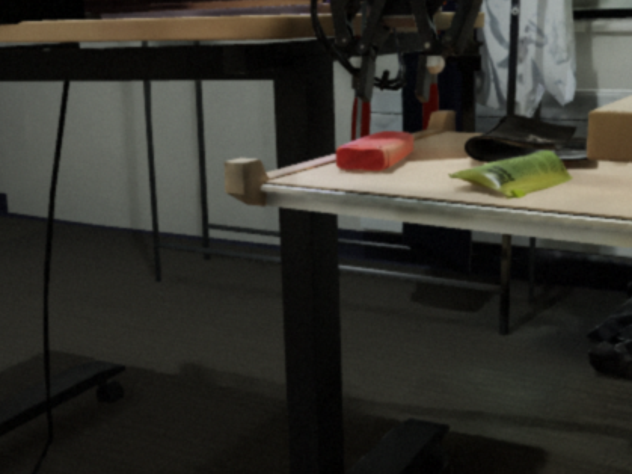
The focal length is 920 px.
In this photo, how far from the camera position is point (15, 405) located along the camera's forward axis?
1.81m

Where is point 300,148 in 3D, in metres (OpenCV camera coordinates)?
(-0.019, -0.110, 1.154)

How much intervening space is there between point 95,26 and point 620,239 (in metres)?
0.70

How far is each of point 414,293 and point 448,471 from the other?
1.12m

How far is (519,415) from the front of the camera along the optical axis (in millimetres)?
1923

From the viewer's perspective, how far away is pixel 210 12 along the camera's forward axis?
113.3 cm

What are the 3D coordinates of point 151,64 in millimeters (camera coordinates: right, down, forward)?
(-223, -234, 1246)

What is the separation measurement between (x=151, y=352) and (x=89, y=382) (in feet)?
1.26

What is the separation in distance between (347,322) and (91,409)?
0.80 metres

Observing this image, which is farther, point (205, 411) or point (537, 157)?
point (205, 411)

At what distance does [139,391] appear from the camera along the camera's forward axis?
208.2 cm

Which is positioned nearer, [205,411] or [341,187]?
[341,187]

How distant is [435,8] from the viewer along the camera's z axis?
32.90 inches

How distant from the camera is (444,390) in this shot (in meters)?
2.06

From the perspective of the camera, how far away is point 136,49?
4.107ft

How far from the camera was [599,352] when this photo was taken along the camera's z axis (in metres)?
2.09

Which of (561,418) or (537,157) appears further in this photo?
(561,418)
